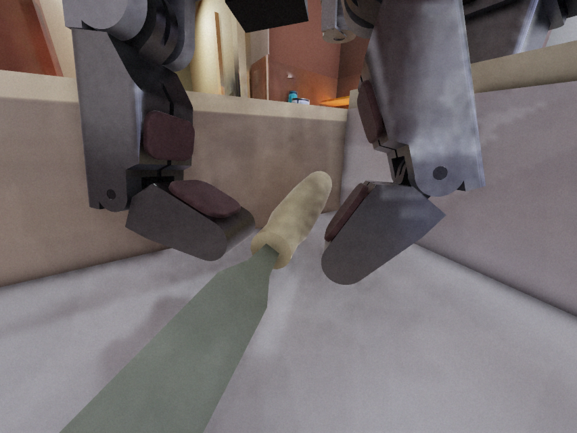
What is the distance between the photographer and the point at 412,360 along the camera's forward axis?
0.297 ft

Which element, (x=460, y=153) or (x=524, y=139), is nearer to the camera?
(x=460, y=153)

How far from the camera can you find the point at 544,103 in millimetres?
101

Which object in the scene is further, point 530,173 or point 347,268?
point 530,173

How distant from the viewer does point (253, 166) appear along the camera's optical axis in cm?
20.8

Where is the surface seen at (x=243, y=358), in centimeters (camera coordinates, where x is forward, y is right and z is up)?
(9.9, -2.0, -6.8)

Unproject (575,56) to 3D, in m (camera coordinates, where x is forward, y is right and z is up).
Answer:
(0.095, 0.161, 0.090)

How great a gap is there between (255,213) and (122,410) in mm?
193

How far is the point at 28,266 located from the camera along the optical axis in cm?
16.1

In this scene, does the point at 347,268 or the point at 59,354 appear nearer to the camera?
the point at 347,268

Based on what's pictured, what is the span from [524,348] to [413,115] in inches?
5.18

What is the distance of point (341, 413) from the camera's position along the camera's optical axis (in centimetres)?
7.6

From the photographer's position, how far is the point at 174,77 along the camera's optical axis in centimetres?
11.9

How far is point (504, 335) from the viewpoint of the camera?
0.098 metres

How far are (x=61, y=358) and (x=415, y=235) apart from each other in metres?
0.170

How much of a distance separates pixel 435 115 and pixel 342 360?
0.363 ft

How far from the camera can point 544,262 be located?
112 millimetres
